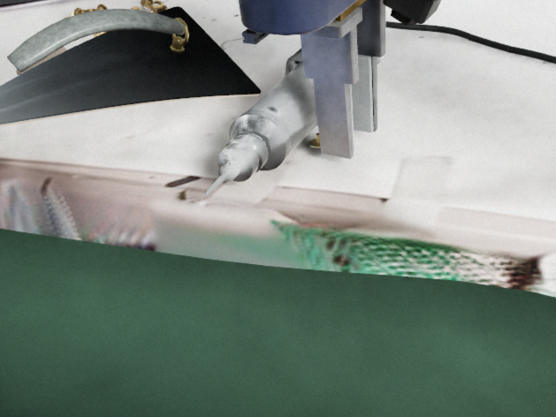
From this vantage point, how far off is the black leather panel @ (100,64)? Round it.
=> around 56 centimeters
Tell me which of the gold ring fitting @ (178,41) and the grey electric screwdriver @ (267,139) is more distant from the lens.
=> the gold ring fitting
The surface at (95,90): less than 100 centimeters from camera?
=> yes
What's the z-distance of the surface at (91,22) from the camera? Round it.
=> around 52 centimeters
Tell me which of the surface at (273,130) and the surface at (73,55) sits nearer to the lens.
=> the surface at (273,130)
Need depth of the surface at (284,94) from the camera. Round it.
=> around 48 centimeters
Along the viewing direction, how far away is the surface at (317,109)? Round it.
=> around 45 centimeters
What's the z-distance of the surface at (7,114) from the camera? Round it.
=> around 48 centimeters
